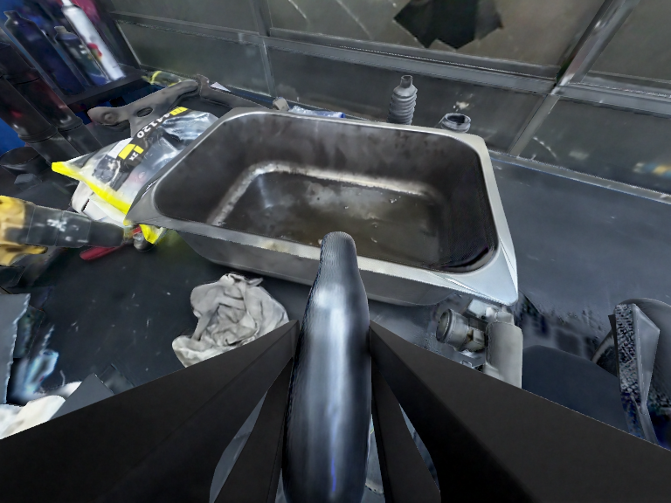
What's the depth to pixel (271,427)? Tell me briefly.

Roughly 64mm from the viewpoint.

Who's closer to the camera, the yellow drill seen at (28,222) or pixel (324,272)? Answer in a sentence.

Pixel (324,272) is the nearer one.

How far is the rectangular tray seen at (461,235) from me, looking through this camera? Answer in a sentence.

Its depth is about 362mm.

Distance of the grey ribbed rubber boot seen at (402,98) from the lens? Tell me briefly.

Somewhere near 437mm.

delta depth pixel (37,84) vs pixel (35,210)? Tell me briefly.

by 138mm

